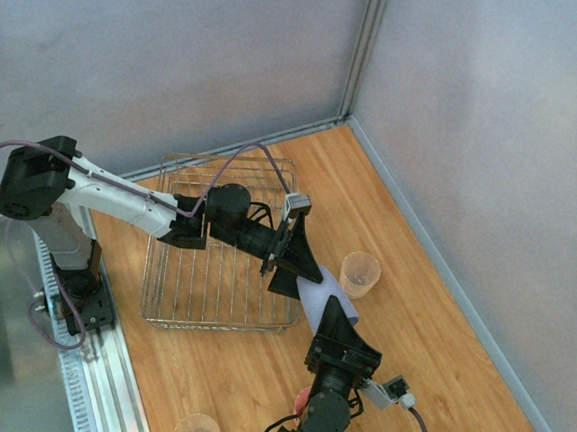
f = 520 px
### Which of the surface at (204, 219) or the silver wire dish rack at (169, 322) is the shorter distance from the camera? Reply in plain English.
It's the surface at (204, 219).

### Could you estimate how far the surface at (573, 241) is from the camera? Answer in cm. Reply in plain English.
Maybe 86.3 centimeters.

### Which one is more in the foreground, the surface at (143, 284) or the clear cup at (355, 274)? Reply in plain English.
It's the surface at (143, 284).

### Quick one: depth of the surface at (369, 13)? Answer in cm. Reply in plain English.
It's 117.4 centimeters away.

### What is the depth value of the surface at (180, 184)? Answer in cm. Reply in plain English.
Somewhere near 125.4 centimeters.

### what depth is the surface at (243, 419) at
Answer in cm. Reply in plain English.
Looks like 100.4 centimeters.

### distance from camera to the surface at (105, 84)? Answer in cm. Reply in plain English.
That's 107.8 centimeters.

